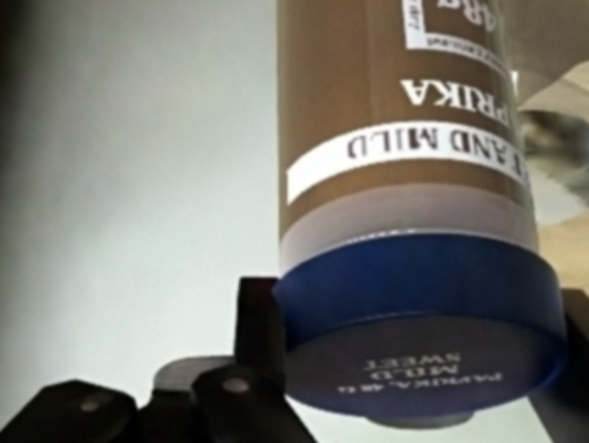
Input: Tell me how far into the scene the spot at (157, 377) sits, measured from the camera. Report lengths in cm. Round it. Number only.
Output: 13
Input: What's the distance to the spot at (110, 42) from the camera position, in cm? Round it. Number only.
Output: 67
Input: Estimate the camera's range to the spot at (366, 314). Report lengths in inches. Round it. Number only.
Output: 5
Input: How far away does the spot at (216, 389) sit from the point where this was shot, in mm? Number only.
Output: 122
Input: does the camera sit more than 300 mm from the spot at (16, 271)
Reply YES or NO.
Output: YES
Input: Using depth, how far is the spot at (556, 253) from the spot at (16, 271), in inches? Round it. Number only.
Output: 13
